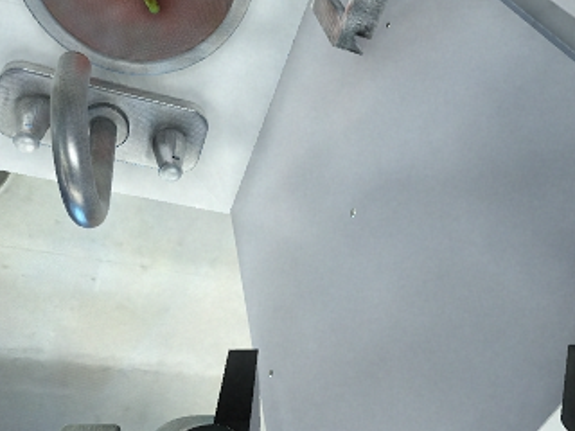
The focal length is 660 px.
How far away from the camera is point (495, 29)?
26.1cm

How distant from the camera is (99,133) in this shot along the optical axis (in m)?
0.484

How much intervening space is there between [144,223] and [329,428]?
851 mm

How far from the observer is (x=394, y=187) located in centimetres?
31.5

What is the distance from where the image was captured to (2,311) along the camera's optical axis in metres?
1.198

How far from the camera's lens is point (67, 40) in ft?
1.586

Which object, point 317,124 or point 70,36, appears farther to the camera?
point 70,36

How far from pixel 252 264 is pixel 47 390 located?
39.20 inches

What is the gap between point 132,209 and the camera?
1115 mm

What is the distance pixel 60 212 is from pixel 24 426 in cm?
56.2

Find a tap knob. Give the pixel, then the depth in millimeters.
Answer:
[36, 108], 471 millimeters

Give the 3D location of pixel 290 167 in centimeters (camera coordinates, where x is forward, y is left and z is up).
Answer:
(46.7, -0.2, 3.3)

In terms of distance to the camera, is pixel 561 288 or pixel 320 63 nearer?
pixel 561 288

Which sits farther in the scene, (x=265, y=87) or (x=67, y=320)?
(x=67, y=320)

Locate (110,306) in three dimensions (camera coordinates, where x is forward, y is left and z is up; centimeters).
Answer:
(123.3, 32.7, -16.8)

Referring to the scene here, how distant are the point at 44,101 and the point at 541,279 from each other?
0.390m

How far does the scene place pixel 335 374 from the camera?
33.8cm

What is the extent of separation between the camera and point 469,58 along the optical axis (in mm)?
275
